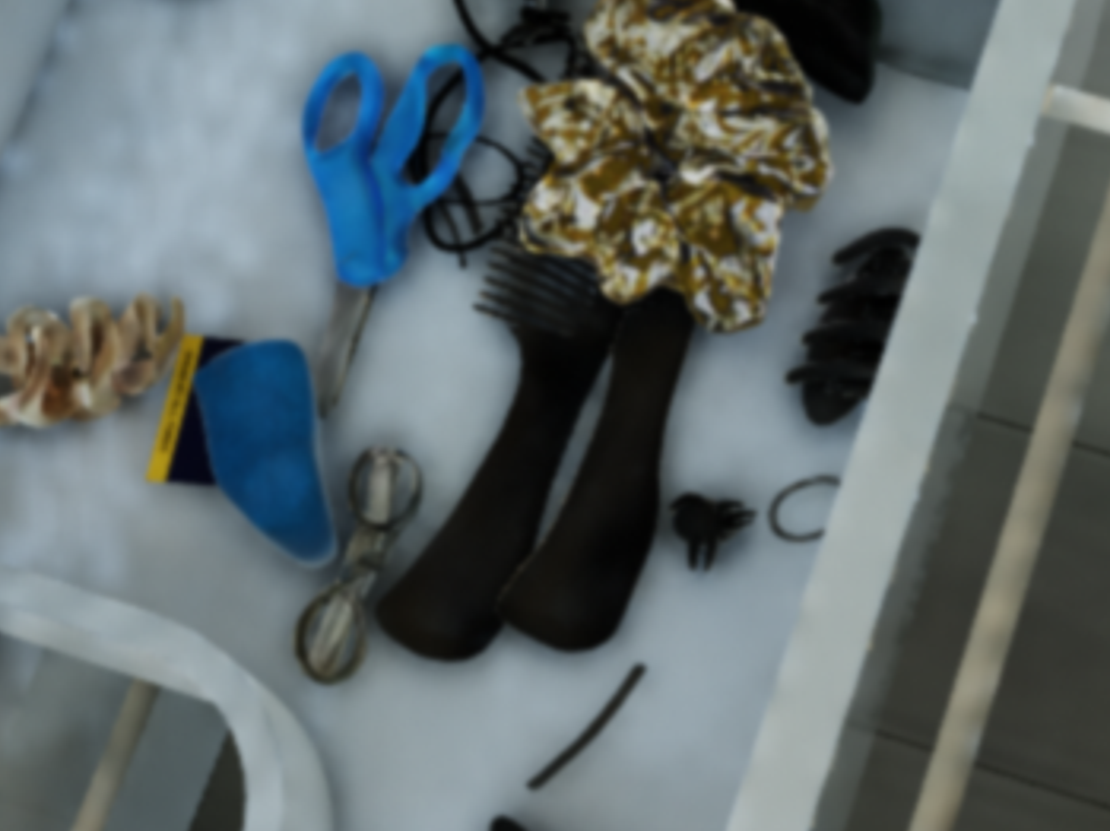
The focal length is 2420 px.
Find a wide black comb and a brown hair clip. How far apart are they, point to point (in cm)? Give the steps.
Wide black comb: pixel (455, 562), depth ≈ 76.7 cm
Brown hair clip: pixel (58, 391), depth ≈ 79.0 cm
Offset across the image ≈ 14.2 cm
Depth offset = 79.0 - 76.7 = 2.3 cm
Straight-line distance = √(offset across the image² + depth offset²) = √(14.2² + 2.3²) = 14.4 cm
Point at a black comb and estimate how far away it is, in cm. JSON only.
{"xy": [581, 559], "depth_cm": 76.1}
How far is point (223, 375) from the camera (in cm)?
74.7
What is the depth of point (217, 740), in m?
1.046
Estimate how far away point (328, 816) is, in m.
0.747
